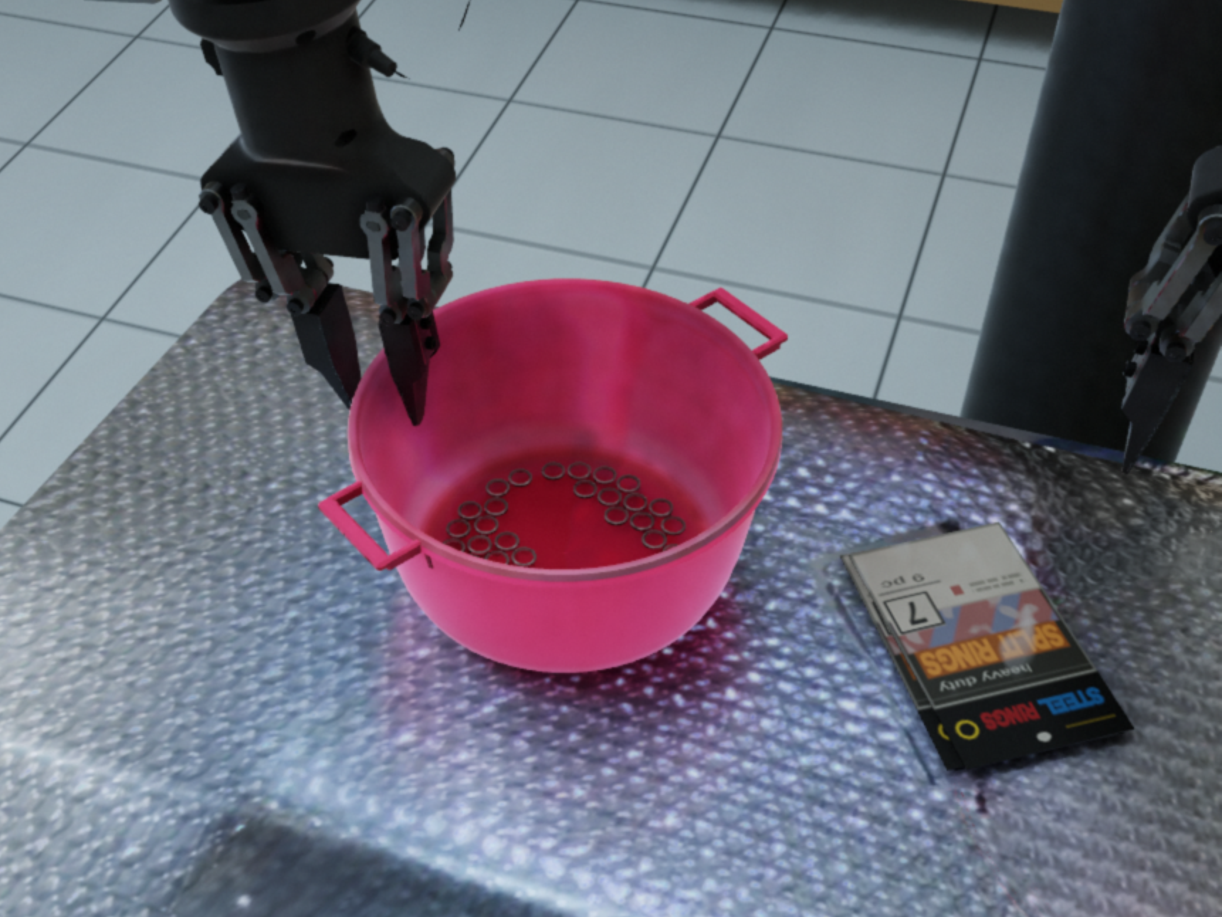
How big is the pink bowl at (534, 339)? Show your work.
Actual span ≈ 16.6 cm
Opposite edges: (355, 392), (751, 520)
Apparent span = √((751 - 355)² + (520 - 392)²) = 416 px
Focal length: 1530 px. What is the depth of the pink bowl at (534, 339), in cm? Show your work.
Distance = focal length · actual span / apparent span = 1530 · 16.6 / 416 = 61.1 cm
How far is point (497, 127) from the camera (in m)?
2.20
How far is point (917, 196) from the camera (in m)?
2.04
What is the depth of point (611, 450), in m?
0.69
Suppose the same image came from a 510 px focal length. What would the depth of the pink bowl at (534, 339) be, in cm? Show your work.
Distance = focal length · actual span / apparent span = 510 · 16.6 / 416 = 20.4 cm
